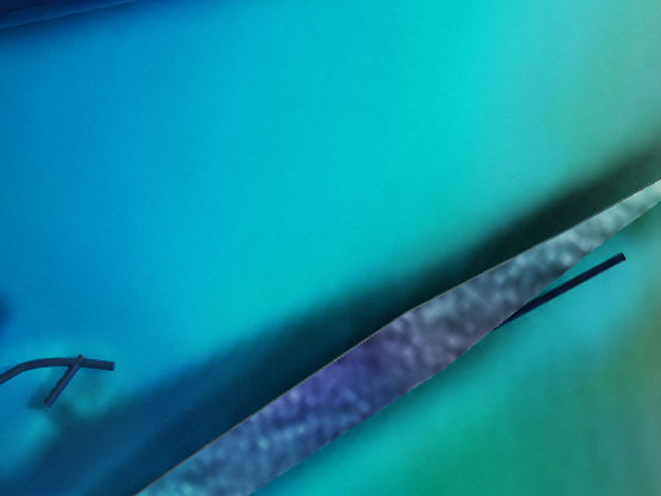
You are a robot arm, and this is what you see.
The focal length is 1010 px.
Input: Distance, the long thin strip seen at (326, 390) to the spot at pixel (282, 429)?
Output: about 0.3 inches
Input: What distance is there between the spot at pixel (391, 356) and the spot at pixel (400, 341)?
Output: about 0.1 inches
Input: How far does the long thin strip seen at (326, 390) lie from the point of view of this shot?
Output: about 5.7 inches
Input: the camera and the spot at pixel (239, 491) more than 10 inches apart?
Output: no
Input: Has the spot at pixel (83, 364) got more than 8 inches of space between it and the camera?
Output: no
Input: Between the spot at pixel (296, 459) and the spot at pixel (347, 390), how far is it?
Output: about 0.5 inches
